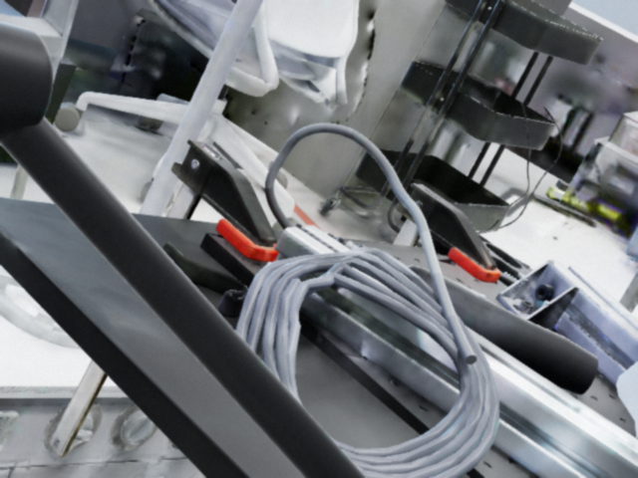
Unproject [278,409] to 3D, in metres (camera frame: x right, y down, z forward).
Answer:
(-0.013, 0.053, 0.403)

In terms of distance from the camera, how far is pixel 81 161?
37.9 cm

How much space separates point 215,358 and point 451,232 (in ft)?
2.183

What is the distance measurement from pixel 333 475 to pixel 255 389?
0.039 m

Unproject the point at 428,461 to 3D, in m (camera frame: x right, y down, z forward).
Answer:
(0.054, 0.111, 0.646)

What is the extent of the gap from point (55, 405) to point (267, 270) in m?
0.490

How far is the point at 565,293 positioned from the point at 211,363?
1.982ft

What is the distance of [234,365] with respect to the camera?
397 mm

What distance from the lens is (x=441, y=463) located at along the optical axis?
645mm

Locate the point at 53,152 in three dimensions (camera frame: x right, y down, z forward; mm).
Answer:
(-76, -25, 373)

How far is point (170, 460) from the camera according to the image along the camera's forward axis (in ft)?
4.257

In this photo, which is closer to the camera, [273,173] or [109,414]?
[273,173]

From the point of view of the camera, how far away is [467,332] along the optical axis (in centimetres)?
71.0

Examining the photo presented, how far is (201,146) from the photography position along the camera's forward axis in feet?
2.847

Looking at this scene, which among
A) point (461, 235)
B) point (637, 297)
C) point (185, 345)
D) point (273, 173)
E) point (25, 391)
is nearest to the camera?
point (185, 345)

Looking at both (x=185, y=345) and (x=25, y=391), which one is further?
(x=25, y=391)

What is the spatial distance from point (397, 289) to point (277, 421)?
0.324 m

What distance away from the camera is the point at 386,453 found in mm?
648

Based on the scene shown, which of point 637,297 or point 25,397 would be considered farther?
point 637,297

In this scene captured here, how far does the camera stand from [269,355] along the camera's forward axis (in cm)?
68.4

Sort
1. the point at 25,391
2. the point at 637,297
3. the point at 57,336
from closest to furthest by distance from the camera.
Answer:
the point at 25,391 < the point at 57,336 < the point at 637,297

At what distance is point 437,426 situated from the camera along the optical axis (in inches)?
26.35
